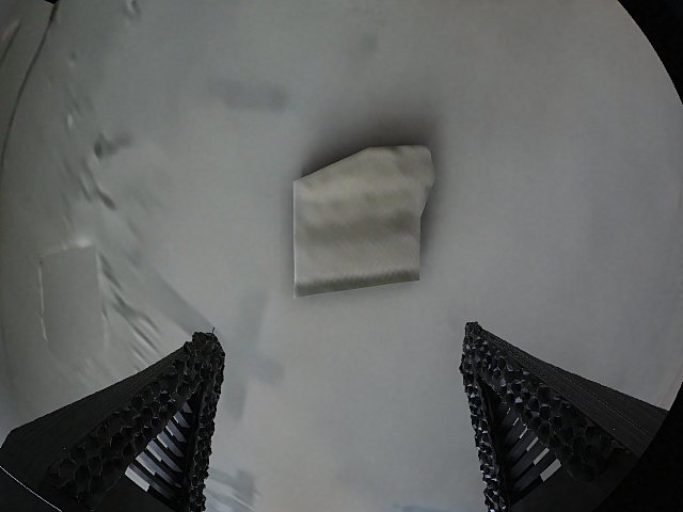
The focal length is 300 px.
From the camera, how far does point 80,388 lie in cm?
15.3

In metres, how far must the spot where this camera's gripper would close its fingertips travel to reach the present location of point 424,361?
0.077

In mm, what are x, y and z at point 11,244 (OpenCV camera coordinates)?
(-264, -9, 139)

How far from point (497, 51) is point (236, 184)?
0.169 metres

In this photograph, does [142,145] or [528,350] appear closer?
[142,145]

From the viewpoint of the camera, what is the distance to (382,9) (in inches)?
5.23

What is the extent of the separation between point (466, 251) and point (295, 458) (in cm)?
16.1

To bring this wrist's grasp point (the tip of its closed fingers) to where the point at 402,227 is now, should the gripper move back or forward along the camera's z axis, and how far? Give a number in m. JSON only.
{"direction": "forward", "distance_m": 0.036}

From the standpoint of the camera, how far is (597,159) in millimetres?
147

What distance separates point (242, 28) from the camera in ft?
0.438

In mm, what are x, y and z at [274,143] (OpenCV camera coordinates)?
(-33, -56, 141)

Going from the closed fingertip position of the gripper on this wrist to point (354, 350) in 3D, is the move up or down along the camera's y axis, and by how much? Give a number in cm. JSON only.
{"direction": "down", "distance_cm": 1.8}

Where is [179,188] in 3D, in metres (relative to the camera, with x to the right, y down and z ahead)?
(-0.084, -0.035, 0.140)

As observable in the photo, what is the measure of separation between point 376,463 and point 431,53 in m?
0.247

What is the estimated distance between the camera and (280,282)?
148mm

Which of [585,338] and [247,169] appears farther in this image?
[585,338]

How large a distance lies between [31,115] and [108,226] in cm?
14.1

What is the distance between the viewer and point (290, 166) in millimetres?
142

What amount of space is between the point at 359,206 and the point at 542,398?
4.16 inches

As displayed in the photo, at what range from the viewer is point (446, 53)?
0.448 ft

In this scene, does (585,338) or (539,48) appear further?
(585,338)

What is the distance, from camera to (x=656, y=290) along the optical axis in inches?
6.26

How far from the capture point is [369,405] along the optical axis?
0.158 m

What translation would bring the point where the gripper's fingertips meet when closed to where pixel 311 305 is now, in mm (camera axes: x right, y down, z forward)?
(-15, -6, 50)

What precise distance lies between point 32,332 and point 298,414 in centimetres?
22.6
